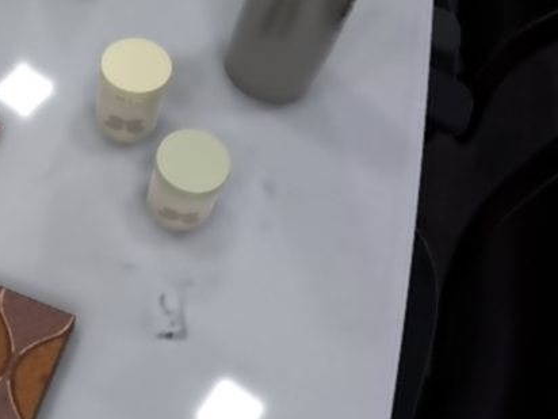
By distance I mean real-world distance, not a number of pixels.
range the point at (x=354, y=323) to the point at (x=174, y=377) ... 145 millimetres
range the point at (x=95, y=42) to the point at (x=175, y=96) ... 87 millimetres
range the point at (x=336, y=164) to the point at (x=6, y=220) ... 271 millimetres
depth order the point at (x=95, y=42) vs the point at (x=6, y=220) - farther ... The point at (x=95, y=42)
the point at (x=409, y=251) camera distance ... 580 millimetres
